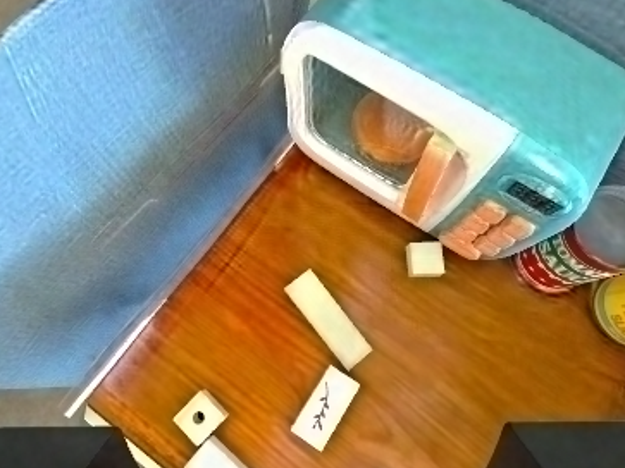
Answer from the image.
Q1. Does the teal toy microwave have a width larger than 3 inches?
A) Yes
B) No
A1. A

